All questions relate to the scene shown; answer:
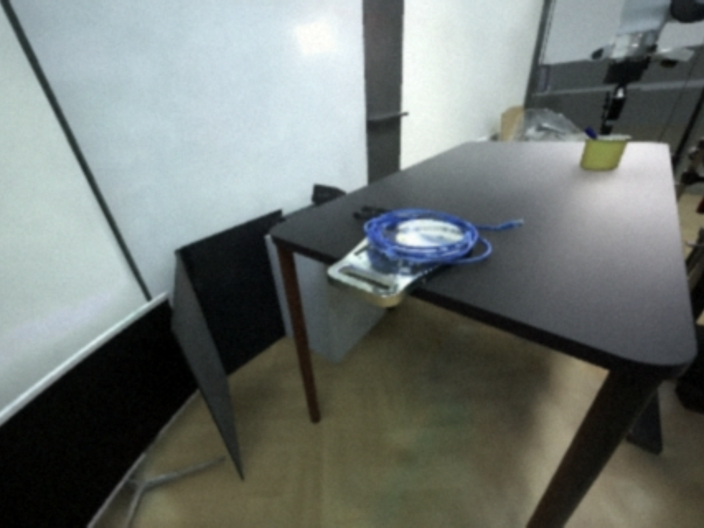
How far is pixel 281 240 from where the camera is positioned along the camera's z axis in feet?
2.119

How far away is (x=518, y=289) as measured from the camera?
0.442 m

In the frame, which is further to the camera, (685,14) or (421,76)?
(421,76)

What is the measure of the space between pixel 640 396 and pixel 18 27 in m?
1.257

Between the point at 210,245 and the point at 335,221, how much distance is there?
555 millimetres

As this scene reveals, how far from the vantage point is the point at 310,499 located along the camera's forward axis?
85.3cm

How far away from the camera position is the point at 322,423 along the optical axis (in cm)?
105.2

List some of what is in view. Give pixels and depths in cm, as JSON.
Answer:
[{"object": "flat metal plate", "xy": [376, 266], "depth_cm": 48.0}, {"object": "coiled blue cable", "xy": [437, 259], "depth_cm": 45.7}, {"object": "yellow mug", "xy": [600, 157], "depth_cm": 89.9}]

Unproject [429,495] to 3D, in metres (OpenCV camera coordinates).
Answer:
(0.211, 0.660, 0.864)

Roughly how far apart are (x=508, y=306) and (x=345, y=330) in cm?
92.4

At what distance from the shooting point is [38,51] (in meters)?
0.604

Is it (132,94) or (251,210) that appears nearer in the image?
(132,94)

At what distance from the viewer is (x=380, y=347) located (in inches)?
53.61

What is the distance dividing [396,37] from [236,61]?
92.7 cm

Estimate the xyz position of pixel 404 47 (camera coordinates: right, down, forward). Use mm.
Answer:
(256, -1125, 1552)

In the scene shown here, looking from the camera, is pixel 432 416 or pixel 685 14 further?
pixel 432 416

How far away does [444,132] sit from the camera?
213.0 cm

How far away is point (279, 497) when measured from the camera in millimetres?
856
